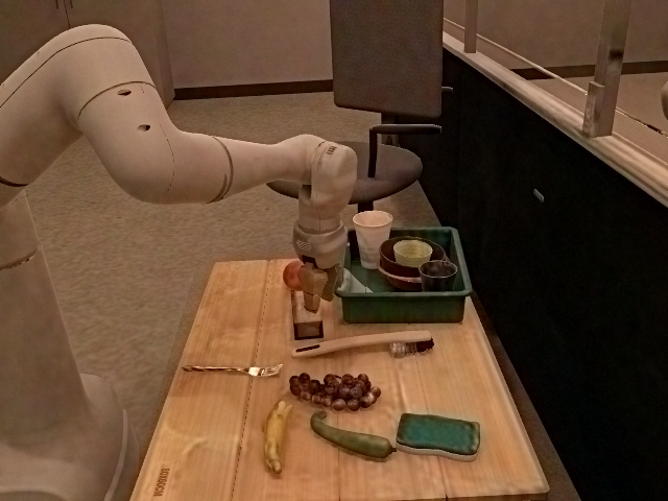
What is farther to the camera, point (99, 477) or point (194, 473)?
point (99, 477)

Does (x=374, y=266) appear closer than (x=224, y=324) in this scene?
No

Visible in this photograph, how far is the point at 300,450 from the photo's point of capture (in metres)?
1.02

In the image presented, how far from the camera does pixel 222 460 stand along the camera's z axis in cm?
100.3

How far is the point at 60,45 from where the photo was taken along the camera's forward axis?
774 millimetres

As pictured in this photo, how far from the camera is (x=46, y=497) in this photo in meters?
1.18

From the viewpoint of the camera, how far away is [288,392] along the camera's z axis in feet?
3.76

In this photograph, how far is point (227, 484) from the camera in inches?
37.70

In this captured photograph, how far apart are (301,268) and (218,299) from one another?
0.36 metres

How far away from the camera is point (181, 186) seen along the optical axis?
0.79m

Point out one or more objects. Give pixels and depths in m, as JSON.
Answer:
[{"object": "metal utensil", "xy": [253, 370], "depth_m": 1.205}, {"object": "green curved vegetable", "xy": [368, 440], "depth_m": 0.982}, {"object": "yellow banana", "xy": [276, 419], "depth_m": 1.037}, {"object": "grey metal cup", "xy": [435, 275], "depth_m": 1.377}, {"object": "dish brush", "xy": [413, 342], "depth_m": 1.242}]

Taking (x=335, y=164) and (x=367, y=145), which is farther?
(x=367, y=145)

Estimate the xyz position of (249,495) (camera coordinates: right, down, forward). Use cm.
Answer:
(-11.9, 34.8, 93.7)

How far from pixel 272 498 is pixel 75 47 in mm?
645

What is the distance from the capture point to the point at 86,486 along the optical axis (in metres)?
1.24

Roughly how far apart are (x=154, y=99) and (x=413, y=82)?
54.89 inches

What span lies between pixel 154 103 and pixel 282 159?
24.7 cm

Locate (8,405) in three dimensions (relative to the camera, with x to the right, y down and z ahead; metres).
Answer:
(-0.587, 0.280, 1.190)
